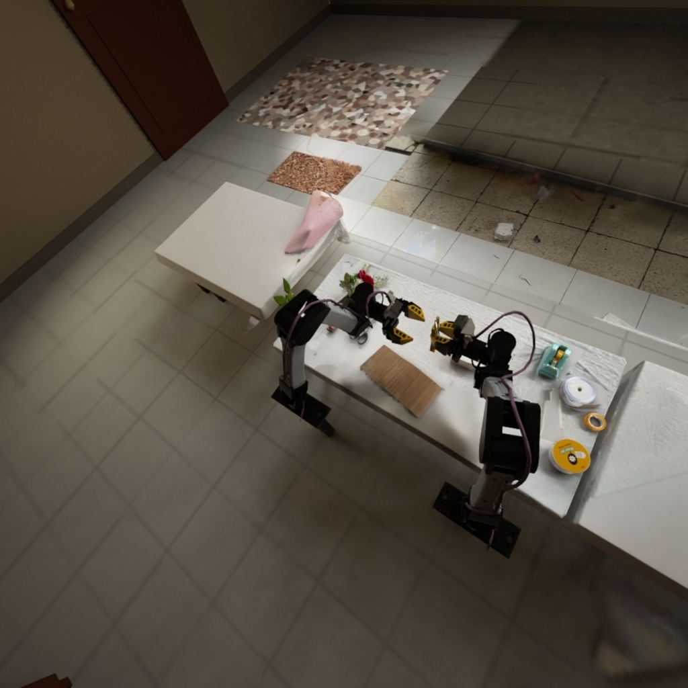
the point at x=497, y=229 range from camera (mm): 1816
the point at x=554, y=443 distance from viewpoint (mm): 913
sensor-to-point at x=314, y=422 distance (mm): 1085
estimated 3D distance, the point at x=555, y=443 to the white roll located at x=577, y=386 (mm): 192
